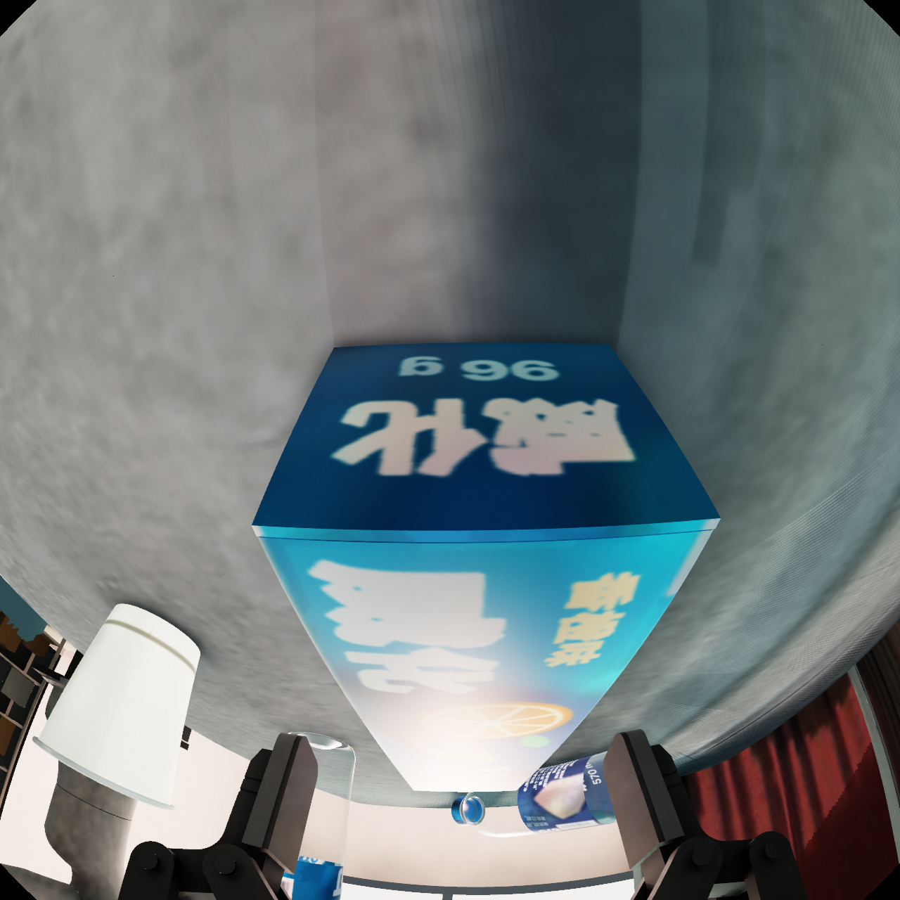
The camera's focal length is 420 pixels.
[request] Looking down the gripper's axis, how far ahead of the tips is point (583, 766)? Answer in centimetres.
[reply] 10.6 centimetres.
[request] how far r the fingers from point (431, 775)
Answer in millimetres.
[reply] 56 millimetres.
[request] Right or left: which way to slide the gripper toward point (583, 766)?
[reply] Right.
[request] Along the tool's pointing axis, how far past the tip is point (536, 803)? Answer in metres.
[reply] 0.092 metres.
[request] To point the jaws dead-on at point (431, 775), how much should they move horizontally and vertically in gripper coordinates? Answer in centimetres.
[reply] 1.1 centimetres left, then 5.2 centimetres down.
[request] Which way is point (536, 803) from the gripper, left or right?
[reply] Right.
